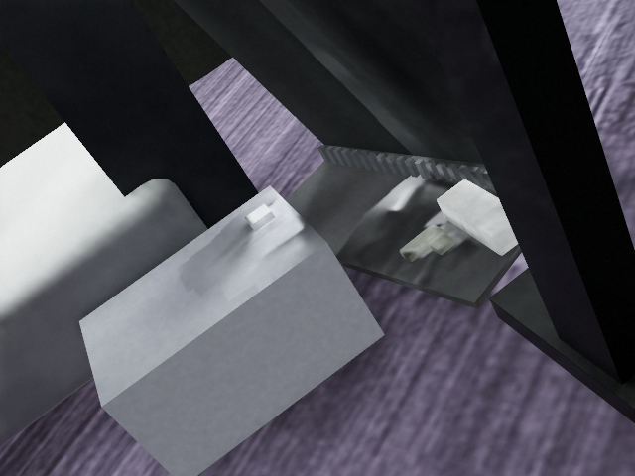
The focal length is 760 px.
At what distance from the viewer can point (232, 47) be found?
103.5cm

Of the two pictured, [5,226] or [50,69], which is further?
[5,226]

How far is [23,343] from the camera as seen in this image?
900mm

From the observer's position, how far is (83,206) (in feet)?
3.13

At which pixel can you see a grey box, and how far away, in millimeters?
(243, 338), 791 millimeters

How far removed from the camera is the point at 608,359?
2.069ft

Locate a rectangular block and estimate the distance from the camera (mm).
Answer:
(482,226), 856 mm

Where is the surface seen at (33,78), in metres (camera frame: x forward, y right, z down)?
(0.824, -0.309, -0.173)

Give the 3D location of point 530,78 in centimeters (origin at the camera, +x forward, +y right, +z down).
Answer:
(47.7, 13.4, -10.0)

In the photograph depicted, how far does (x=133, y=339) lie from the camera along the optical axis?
81.9cm

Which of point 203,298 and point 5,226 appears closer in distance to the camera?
point 203,298

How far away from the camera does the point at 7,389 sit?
2.996 feet

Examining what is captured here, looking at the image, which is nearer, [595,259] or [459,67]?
[459,67]

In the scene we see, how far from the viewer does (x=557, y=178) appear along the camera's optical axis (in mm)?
520

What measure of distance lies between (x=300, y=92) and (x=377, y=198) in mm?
184

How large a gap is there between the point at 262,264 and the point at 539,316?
0.948ft

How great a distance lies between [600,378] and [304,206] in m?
0.57

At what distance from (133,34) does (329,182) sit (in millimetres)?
399

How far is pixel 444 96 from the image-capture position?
2.816 feet
